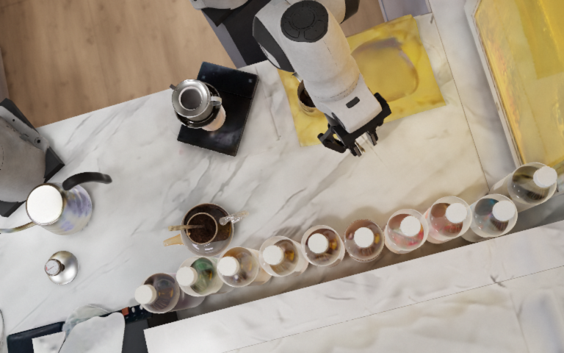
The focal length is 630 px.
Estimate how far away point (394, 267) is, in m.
1.046
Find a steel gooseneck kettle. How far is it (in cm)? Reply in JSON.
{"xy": [49, 213], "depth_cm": 126.2}
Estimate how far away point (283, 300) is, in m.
1.061
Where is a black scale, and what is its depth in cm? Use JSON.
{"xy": [242, 84], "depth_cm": 133.5}
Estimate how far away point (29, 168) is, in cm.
131.5
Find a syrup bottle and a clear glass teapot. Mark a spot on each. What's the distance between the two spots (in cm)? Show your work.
Syrup bottle: pixel (535, 190), depth ≈ 100.5 cm
Clear glass teapot: pixel (206, 243), depth ≈ 124.3 cm
Gap across the image ≈ 56.5 cm
Depth gap = 124.3 − 100.5 = 23.8 cm
Total distance = √(gap across the image² + depth gap²) = √(56.5² + 23.8²) = 61.3 cm
